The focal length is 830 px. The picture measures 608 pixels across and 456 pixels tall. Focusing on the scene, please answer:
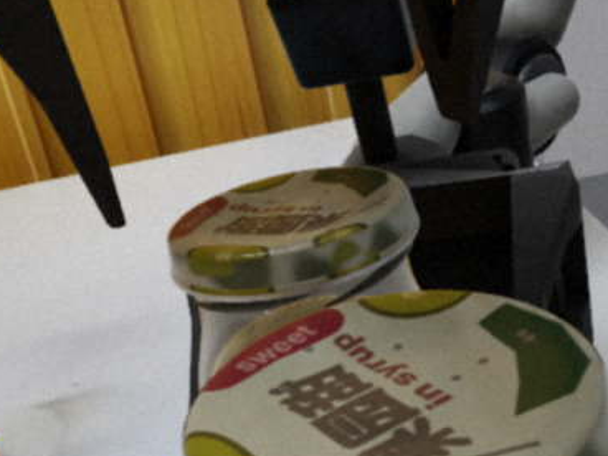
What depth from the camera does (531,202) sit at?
25.1 centimetres

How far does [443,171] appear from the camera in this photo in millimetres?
285

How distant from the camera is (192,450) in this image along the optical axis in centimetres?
10.4

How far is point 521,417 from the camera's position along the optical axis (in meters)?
0.098

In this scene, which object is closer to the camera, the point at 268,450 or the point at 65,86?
the point at 268,450

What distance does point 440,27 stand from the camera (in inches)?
7.71

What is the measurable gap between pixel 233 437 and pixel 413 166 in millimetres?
196

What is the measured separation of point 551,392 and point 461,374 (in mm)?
15

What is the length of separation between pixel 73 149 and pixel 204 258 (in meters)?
0.034

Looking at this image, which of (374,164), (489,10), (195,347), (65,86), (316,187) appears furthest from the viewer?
(374,164)

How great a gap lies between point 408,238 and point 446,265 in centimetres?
13.4

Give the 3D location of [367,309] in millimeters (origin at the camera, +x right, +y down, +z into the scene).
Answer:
(10, 13, 131)

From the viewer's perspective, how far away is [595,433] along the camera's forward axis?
0.093 metres

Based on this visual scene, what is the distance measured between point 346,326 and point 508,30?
328 millimetres

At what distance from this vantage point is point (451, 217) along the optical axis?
27.4 centimetres

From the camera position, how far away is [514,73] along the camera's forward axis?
0.402m

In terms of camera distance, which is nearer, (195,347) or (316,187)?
(316,187)

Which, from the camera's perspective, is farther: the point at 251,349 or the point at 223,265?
the point at 223,265

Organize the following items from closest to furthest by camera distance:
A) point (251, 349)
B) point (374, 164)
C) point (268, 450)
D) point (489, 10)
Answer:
point (268, 450) → point (251, 349) → point (489, 10) → point (374, 164)

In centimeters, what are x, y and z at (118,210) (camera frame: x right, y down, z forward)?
(-3.8, -0.4, 17.0)

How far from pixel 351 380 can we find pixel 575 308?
0.565 feet

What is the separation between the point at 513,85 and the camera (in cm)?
37.1

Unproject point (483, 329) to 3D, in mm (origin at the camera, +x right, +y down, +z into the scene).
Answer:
(26, 15, 120)
